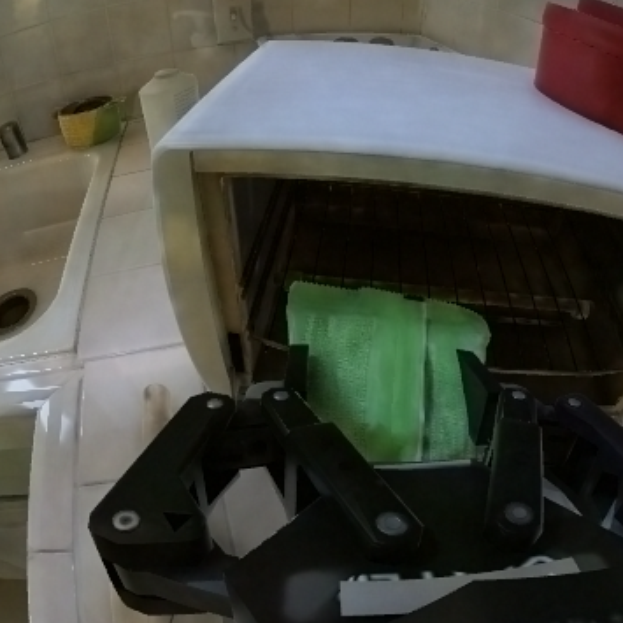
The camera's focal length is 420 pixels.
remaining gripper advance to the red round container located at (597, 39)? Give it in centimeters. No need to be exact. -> 5 centimeters.
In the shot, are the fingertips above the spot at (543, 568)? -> Yes.
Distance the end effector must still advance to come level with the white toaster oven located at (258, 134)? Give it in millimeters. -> 13 millimeters.
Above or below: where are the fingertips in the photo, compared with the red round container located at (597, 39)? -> Below.
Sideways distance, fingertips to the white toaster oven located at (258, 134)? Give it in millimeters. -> Left: 49 millimeters.
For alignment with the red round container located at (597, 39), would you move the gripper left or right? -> Right.
